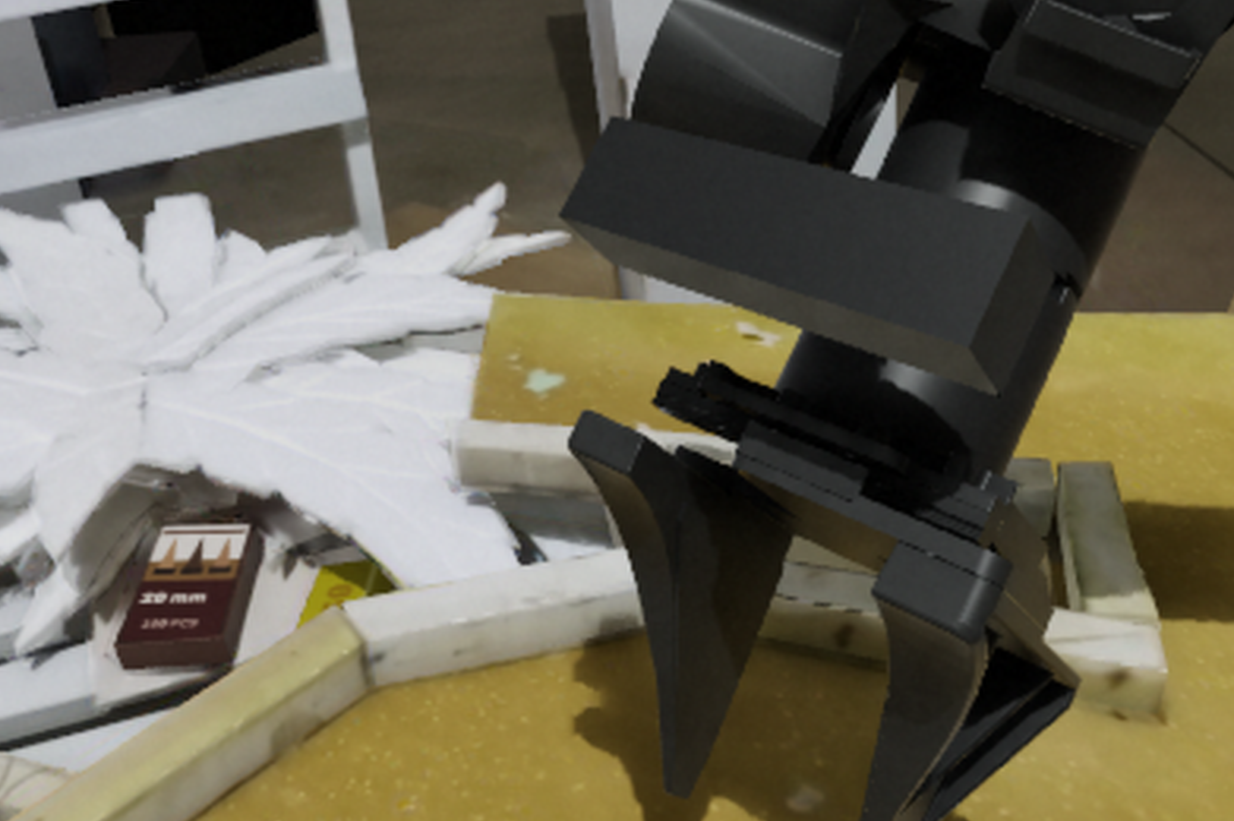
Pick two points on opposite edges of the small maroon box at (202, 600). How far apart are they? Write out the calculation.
Actual size ~ 6.2 cm
Endpoints: (139, 583), (246, 612)
Size in pixels = sqrt((246 - 139)**2 + (612 - 583)**2) = 111 px
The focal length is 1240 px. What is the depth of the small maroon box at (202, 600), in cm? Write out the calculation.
Depth = focal length * actual size / size in pixels = 1240 * 6.2 / 111 = 69.3 cm
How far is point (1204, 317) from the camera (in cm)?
71.2
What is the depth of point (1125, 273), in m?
1.791
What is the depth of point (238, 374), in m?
0.771
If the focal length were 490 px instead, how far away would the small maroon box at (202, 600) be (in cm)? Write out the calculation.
Depth = focal length * actual size / size in pixels = 490 * 6.2 / 111 = 27.4 cm
